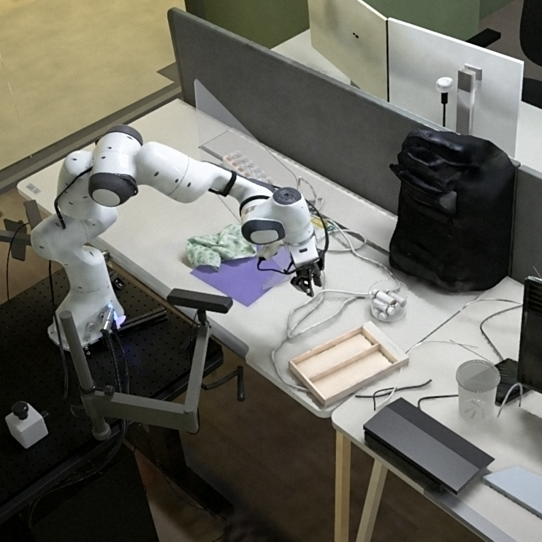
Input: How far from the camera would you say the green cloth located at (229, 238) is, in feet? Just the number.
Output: 10.6
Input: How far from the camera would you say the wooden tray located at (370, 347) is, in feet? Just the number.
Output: 9.2
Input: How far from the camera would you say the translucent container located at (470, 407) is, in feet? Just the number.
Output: 8.4
